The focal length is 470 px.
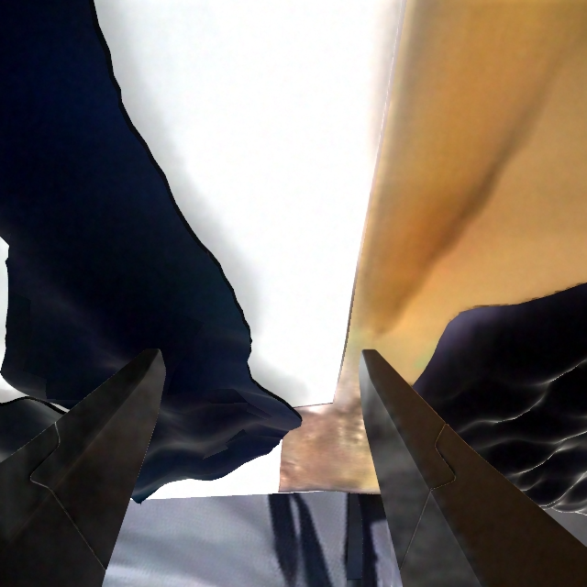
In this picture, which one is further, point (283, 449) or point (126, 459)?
point (283, 449)

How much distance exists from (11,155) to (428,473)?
0.10 metres

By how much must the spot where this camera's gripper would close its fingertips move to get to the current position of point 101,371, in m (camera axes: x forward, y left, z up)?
(0.035, 0.060, -0.010)

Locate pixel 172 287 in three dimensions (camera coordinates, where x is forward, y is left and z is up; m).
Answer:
(0.137, 0.035, 0.002)

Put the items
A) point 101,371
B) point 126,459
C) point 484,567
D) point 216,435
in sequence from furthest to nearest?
point 216,435 → point 101,371 → point 126,459 → point 484,567

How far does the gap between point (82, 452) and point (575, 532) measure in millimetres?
1755

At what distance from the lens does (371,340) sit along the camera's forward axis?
169 mm

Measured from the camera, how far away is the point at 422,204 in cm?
12.1

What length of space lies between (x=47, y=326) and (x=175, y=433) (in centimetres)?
8.3

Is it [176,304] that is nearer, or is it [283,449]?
[176,304]

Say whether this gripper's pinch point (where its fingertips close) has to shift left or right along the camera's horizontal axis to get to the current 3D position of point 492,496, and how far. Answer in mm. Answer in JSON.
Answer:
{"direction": "right", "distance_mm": 43}

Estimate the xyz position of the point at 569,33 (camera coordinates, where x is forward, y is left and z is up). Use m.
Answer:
(0.088, -0.051, 0.048)

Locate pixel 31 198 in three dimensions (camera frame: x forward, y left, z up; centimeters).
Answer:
(10.3, 5.7, 2.1)

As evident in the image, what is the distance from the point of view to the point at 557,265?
0.14 metres

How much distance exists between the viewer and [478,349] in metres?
0.17

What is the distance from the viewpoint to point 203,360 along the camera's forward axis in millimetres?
166

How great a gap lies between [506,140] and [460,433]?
0.482 ft

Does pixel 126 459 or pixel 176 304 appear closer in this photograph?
pixel 126 459

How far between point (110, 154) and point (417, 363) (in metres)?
0.13

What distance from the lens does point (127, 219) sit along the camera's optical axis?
0.12 m

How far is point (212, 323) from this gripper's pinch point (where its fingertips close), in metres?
0.02

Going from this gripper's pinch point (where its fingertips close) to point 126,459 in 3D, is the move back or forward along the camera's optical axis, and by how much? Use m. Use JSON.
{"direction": "back", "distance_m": 0.023}

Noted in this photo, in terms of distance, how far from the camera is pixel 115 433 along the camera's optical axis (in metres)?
0.10

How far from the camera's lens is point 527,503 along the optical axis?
78 mm

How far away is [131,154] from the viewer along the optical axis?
0.10m

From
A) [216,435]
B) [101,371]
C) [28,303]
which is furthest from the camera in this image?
[216,435]

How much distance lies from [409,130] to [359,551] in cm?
152.7
